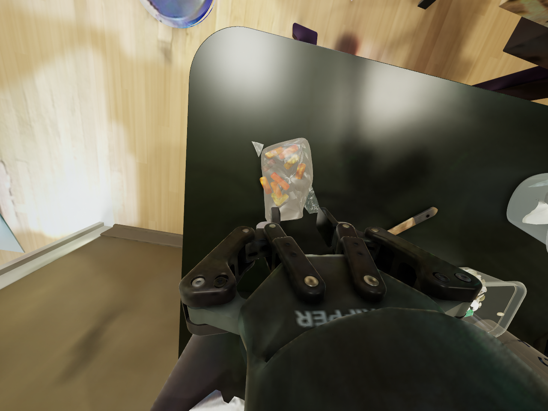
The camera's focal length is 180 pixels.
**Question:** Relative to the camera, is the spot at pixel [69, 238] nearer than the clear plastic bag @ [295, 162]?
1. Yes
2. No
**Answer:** 2. No

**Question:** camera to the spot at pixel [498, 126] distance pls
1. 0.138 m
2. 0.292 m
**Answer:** 2. 0.292 m

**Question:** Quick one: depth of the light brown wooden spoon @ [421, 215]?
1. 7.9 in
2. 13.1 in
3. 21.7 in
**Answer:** 2. 13.1 in

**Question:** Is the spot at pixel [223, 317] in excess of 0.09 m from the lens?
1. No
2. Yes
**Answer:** 1. No

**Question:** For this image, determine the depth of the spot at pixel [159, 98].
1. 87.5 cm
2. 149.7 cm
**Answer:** 1. 87.5 cm

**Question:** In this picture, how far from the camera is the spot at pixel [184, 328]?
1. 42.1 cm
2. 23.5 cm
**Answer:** 1. 42.1 cm

